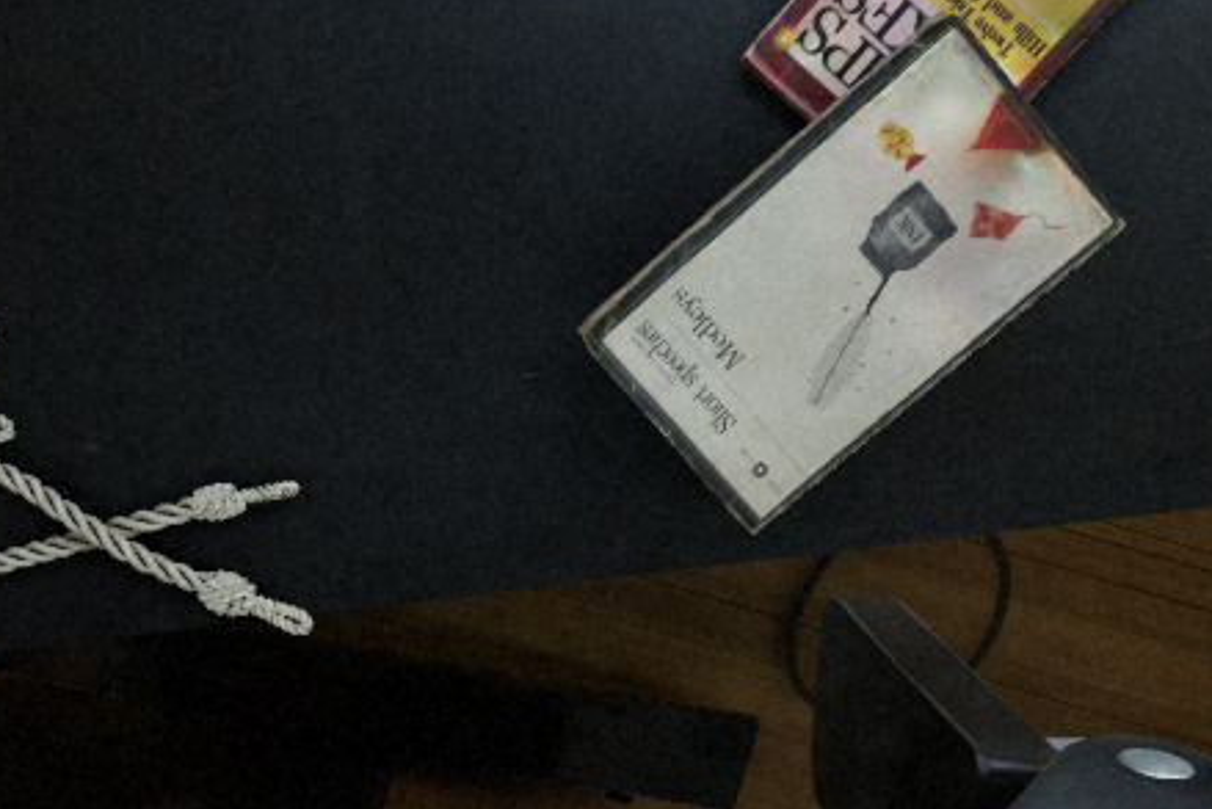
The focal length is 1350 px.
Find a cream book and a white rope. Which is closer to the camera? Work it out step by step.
Cream book: pixel (755, 374), depth ≈ 52.4 cm
White rope: pixel (241, 597), depth ≈ 65.0 cm
Compare the depths: 52.4 < 65.0
Closer to the camera: cream book
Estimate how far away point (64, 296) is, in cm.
64.6
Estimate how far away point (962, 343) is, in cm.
51.6
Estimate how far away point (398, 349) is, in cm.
63.6
